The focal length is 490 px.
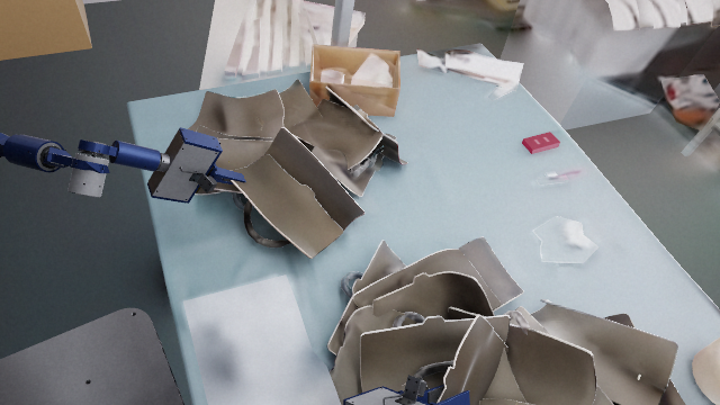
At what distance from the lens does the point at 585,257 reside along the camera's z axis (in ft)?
3.94

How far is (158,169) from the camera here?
3.158 ft

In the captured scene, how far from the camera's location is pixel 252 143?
1242 mm

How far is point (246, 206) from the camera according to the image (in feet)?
3.70

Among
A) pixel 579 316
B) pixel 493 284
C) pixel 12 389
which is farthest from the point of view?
pixel 12 389

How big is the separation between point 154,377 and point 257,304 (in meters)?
0.50

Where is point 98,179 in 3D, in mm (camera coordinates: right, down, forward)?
(-465, -41, 872)

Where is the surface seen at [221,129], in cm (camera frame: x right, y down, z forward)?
(-37.9, -19.8, 133.6)

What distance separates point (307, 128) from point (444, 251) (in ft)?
1.64

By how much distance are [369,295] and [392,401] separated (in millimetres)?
288

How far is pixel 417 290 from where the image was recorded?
102.3 cm

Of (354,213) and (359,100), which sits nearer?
(354,213)

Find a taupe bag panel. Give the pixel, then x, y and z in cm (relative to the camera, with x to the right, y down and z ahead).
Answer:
(478, 366), at (21.4, 29.4, 88.2)

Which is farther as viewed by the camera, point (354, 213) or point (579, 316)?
point (354, 213)

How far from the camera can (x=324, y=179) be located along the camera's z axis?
1.20 meters

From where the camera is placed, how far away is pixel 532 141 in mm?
1452

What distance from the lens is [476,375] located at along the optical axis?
2.891ft

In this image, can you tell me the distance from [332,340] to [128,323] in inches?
29.68
